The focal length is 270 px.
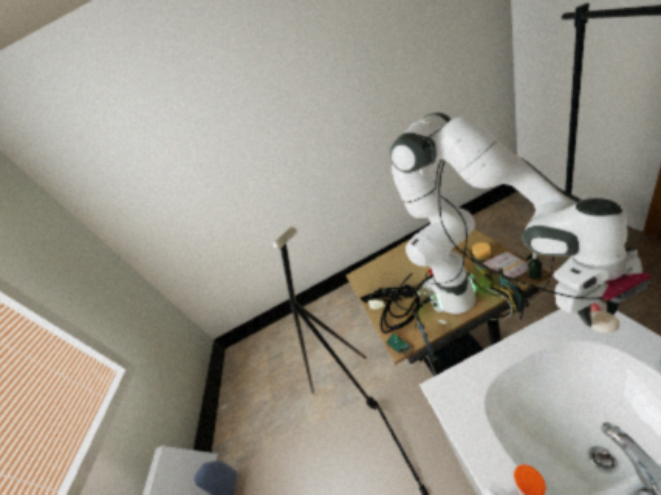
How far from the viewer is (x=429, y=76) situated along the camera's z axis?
6.541ft

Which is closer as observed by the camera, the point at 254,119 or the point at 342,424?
the point at 342,424

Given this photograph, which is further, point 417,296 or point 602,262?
point 417,296

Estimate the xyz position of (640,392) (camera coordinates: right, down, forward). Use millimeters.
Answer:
(784, 366, 686)

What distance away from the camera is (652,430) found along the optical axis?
654 millimetres

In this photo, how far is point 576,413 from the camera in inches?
29.52

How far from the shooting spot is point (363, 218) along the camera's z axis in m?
2.42

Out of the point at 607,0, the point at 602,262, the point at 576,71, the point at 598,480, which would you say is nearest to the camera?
the point at 602,262

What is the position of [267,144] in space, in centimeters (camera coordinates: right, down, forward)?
(-45.6, -74.0, 193.6)

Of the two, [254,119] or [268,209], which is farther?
[268,209]

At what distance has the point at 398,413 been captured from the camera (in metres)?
1.63

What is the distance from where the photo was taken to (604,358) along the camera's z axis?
744 millimetres

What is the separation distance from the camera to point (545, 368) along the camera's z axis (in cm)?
79.3

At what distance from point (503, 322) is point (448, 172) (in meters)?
1.33

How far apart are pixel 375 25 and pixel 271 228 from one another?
62.25 inches

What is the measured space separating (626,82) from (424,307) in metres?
1.81

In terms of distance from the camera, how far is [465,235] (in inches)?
34.96

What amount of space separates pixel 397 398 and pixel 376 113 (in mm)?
1978

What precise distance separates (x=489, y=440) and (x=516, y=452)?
0.07 m

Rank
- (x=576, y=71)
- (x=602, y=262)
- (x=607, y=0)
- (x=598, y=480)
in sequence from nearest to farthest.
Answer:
(x=602, y=262), (x=598, y=480), (x=576, y=71), (x=607, y=0)

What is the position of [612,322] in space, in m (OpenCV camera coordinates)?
(0.719, 0.190, 0.691)

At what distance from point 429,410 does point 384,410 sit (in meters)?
0.27

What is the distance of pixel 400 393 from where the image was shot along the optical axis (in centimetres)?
171.1
